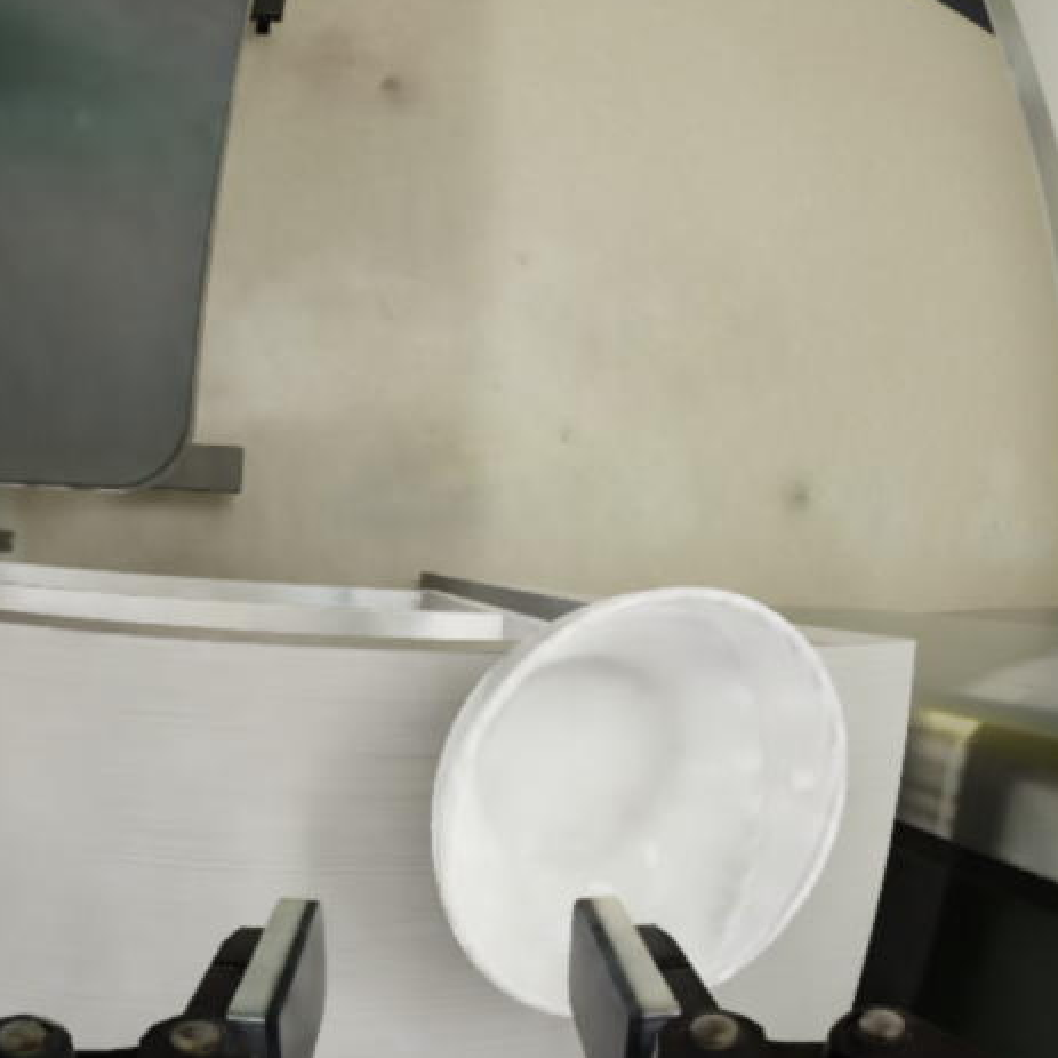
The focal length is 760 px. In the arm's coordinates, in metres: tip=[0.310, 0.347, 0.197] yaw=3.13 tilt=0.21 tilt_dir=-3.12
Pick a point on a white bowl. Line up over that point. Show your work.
White bowl: pixel (554, 794)
Going straight down, the gripper lands at: (350, 738)
Error right in the image ≈ 0.071 m
Error up in the image ≈ -0.023 m
Image right, in the arm's axes = (cos(yaw), sin(yaw)) = (cos(3.13), sin(3.13)) = (-1.000, 0.012)
Image up, in the arm's axes = (-sin(yaw), cos(yaw)) = (-0.012, -1.000)
Move = error right × image right + error up × image up = 0.071 × (-1.000, 0.012) + (-0.023) × (-0.012, -1.000) = (-0.071, 0.024) m
Target = tip + move = (0.310, 0.347) + (-0.071, 0.024) = (0.239, 0.371) m
Length of the move = √((-0.071)² + 0.024²) = 0.075 m
Lined up before moving (within 0.02 m)? 0.075 ≥ 0.02, so no
